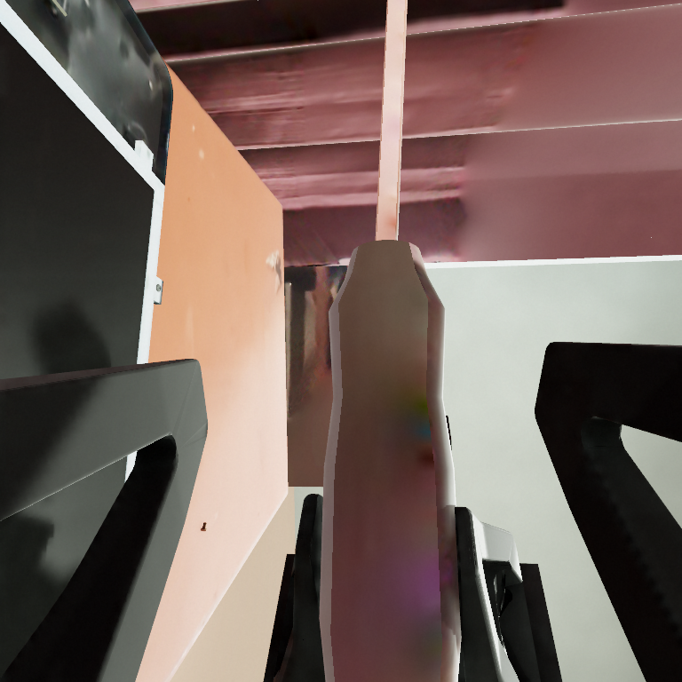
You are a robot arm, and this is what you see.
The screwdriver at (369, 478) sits 0.095 m from the camera.
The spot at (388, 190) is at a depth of 0.120 m.
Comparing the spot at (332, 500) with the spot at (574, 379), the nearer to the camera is the spot at (574, 379).
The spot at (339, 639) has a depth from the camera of 0.092 m.
